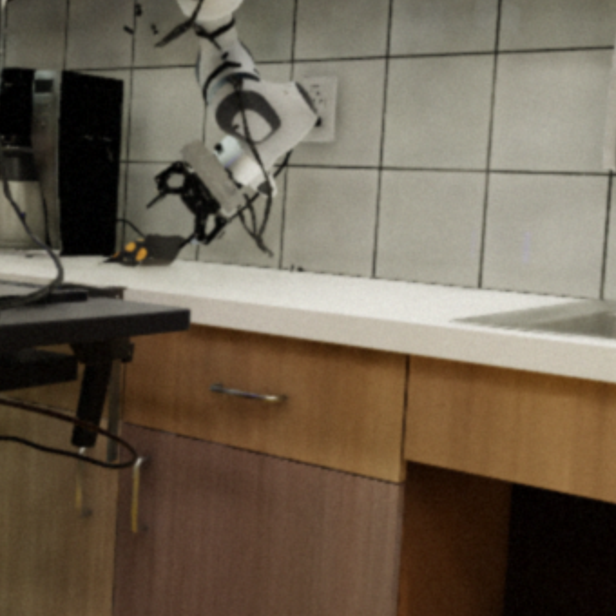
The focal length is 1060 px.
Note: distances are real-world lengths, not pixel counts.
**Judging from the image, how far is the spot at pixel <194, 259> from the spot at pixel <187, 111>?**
0.31m

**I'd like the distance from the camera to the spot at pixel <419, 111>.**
1.91m

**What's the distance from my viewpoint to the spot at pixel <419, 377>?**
1.28m

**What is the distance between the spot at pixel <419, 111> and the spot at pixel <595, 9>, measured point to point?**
0.33m

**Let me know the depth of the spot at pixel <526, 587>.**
1.64m

